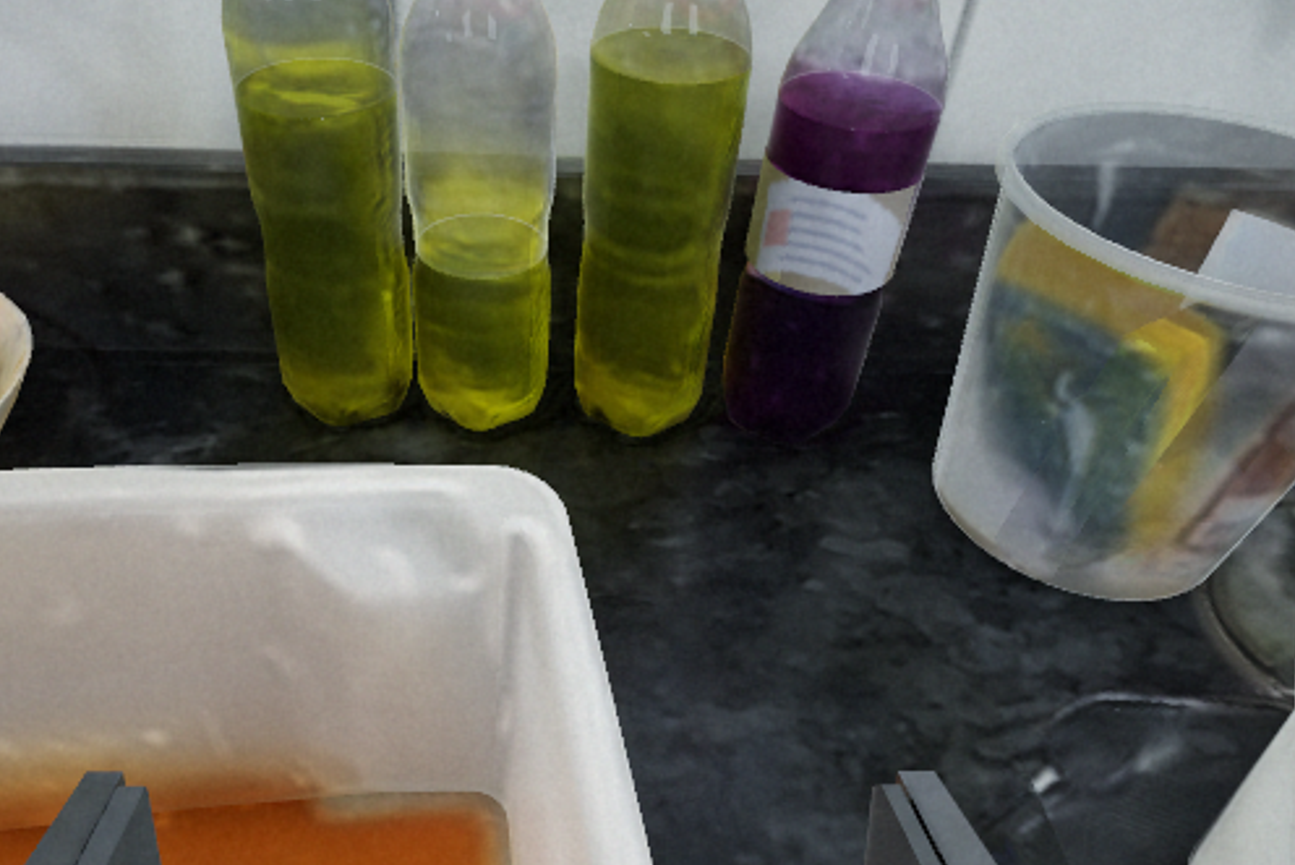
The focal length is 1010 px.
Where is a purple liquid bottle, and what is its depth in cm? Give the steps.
Pixel: (836, 111)
Edge pixels: (762, 166), (913, 211)
Size in the image = sqrt((913 - 762)**2 + (211 - 166)**2) = 158 px
Physical size ~ 6.0 cm
Distance from the camera = focal length * physical size / size in the image = 1010 * 6.0 / 158 = 38.4 cm
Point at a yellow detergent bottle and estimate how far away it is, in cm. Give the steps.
Pixel: (361, 354)
Edge pixels: (251, 188), (401, 178)
Size in the image = sqrt((401 - 251)**2 + (188 - 178)**2) = 150 px
Physical size ~ 5.8 cm
Distance from the camera = focal length * physical size / size in the image = 1010 * 5.8 / 150 = 39.1 cm
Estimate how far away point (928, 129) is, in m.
0.364
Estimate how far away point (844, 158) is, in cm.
36.6
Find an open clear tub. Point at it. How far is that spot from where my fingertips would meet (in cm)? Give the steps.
Where the fingertips would meet: at (510, 831), depth ~ 11.4 cm
Open clear tub: at (1113, 333), depth ~ 32.2 cm
Forward = object depth - fingertip depth = 32.2 - 11.4 = 20.8 cm
Right of the fingertips ~ 19.3 cm
Down from the fingertips ~ -8.4 cm
Distance = sqrt(forward**2 + right**2 + down**2) = sqrt(20.8**2 + 19.3**2 + (-8.4)**2) = 29.6 cm
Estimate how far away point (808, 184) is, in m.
0.378
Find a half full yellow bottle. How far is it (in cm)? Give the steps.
Pixel: (476, 314)
Edge pixels: (405, 188), (552, 188)
Size in the image = 552 - 405 = 147 px
Physical size ~ 5.8 cm
Distance from the camera = focal length * physical size / size in the image = 1010 * 5.8 / 147 = 39.9 cm
